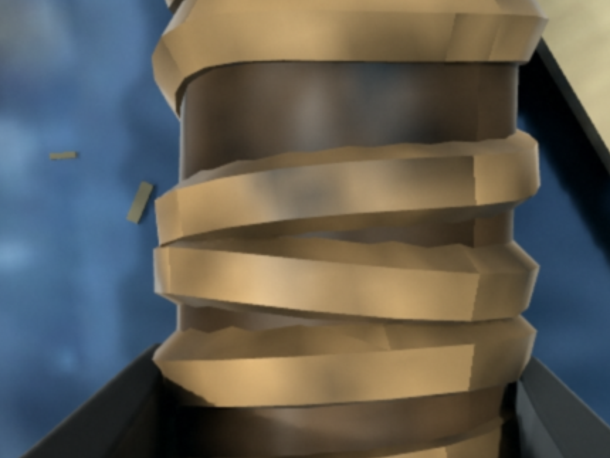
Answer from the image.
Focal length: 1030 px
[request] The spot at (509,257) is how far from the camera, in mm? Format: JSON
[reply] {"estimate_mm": 101}
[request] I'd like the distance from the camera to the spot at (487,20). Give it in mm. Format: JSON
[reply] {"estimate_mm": 95}
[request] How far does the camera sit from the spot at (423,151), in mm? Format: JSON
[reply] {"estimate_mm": 94}
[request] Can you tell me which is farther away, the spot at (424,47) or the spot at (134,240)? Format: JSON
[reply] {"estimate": "spot at (134,240)"}
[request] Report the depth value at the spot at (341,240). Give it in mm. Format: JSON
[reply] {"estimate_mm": 94}
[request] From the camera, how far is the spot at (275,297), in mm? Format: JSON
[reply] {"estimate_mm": 93}
